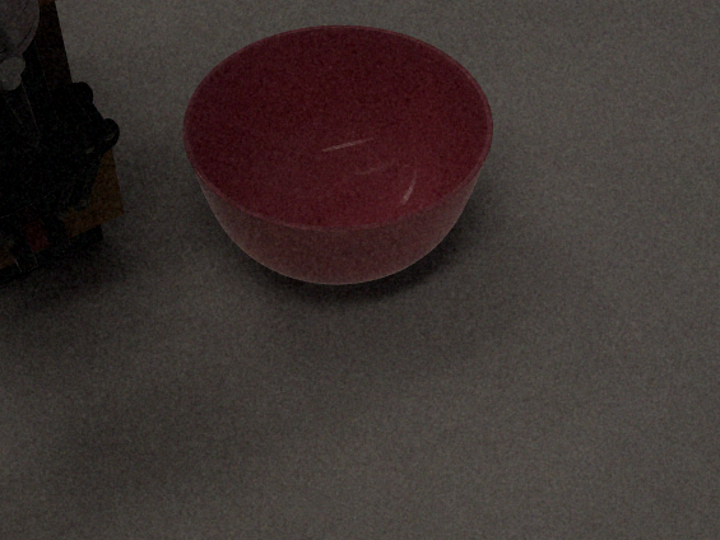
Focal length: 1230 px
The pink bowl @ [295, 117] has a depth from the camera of 67 centimeters.
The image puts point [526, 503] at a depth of 55 centimeters.
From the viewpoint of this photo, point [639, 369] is 60 centimeters away.
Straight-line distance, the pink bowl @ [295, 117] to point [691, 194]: 22 centimeters.
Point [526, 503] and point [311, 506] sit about 10 centimeters from each other.
